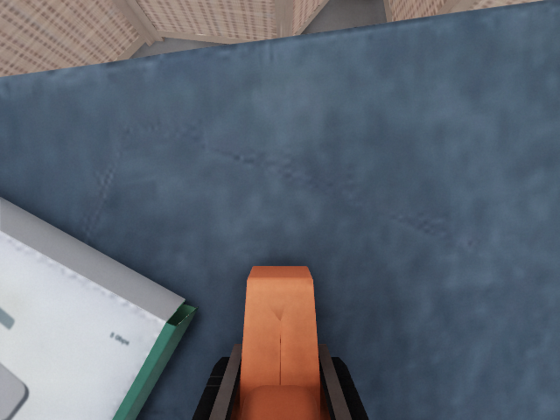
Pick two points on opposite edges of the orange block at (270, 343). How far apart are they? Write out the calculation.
Real size ≈ 3.1 cm
Edge pixels: (242, 343), (317, 343)
Size in the image = 317 - 242 = 75 px
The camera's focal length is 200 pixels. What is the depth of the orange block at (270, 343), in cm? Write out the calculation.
Distance = focal length * real size / size in the image = 200 * 3.1 / 75 = 8.3 cm
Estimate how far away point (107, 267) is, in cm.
10.4
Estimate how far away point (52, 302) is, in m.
0.09
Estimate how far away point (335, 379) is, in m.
0.08
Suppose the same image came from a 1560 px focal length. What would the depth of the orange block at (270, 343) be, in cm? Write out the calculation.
Distance = focal length * real size / size in the image = 1560 * 3.1 / 75 = 64.5 cm
